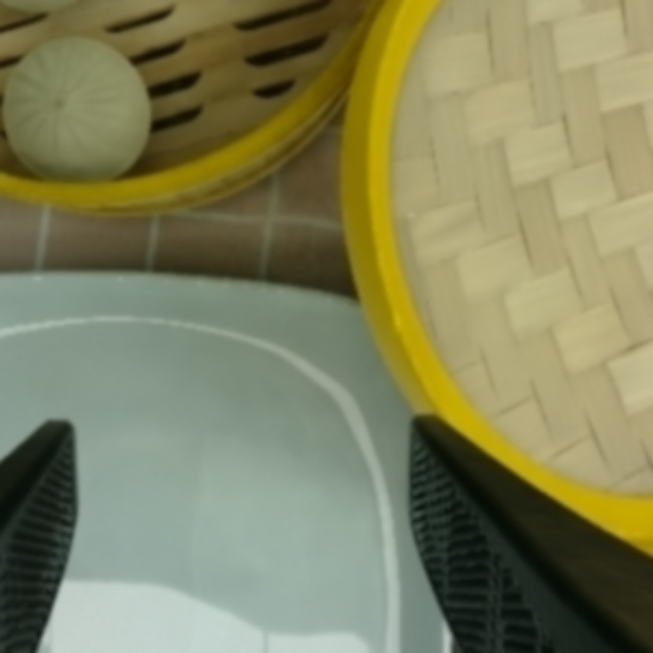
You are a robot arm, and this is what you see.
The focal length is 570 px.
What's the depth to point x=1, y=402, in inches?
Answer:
Point x=1, y=402 sits about 9.1 inches away.
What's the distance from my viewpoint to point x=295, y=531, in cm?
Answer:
Depth: 25.1 centimetres.
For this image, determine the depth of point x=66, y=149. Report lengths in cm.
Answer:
About 16.7 centimetres from the camera.
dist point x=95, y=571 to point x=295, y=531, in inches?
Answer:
The distance is about 3.2 inches.
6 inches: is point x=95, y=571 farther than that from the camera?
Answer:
yes
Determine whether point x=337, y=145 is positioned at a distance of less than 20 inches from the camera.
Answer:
yes
